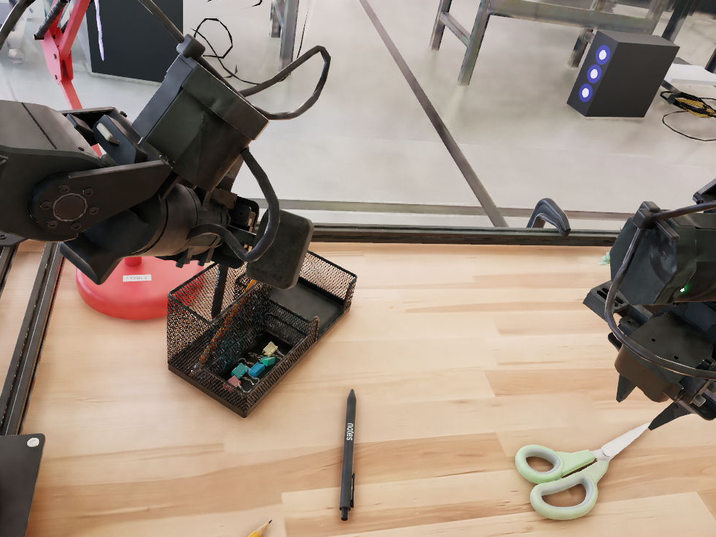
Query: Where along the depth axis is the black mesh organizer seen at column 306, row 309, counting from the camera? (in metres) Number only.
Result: 0.706
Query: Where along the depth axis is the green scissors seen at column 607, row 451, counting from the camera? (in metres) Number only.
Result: 0.615
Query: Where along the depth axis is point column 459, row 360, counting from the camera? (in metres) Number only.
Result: 0.691
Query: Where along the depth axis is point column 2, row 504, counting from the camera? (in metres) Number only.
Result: 0.452
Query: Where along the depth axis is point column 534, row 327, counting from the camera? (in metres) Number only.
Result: 0.761
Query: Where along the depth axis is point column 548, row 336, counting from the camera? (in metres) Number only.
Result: 0.753
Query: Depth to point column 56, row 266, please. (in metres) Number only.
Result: 0.664
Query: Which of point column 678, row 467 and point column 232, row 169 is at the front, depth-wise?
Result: point column 232, row 169
